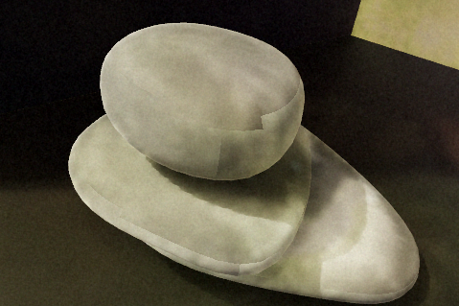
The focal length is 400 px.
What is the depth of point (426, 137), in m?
0.190
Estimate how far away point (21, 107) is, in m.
0.136
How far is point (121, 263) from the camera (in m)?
0.089
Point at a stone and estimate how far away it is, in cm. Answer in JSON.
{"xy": [219, 78], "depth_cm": 6.7}
